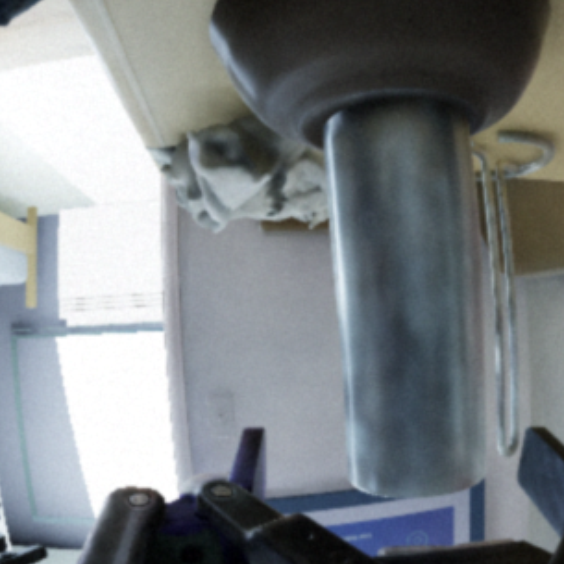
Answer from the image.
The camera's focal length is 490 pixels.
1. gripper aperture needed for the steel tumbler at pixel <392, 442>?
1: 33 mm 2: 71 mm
2
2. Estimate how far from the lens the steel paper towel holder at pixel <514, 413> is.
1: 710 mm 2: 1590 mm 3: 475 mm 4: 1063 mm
3
